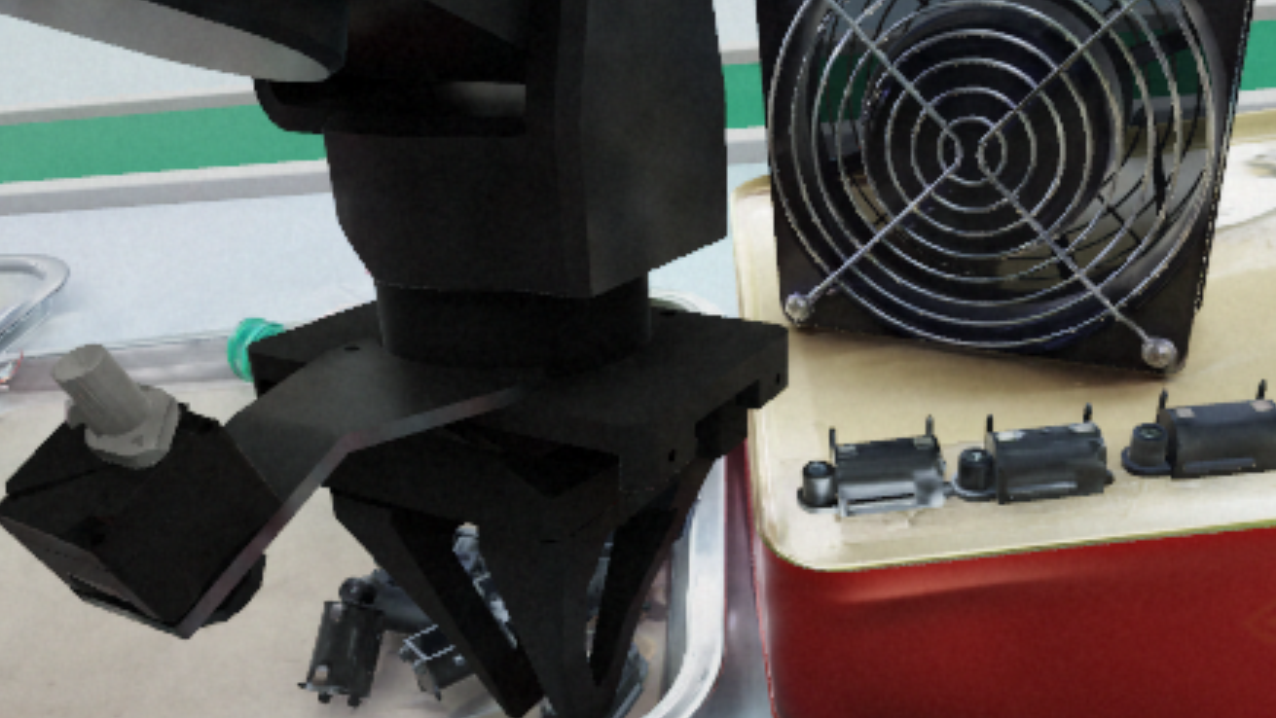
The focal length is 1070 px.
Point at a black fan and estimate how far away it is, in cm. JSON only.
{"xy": [1081, 144], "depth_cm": 26.8}
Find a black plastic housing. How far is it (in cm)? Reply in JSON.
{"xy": [354, 666], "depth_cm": 30.0}
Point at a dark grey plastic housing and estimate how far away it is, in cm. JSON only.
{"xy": [1052, 456], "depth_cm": 25.1}
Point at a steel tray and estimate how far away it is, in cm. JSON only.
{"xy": [705, 541], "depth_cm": 32.0}
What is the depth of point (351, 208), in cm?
19.3
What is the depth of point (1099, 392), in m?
0.29
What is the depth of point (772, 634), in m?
0.27
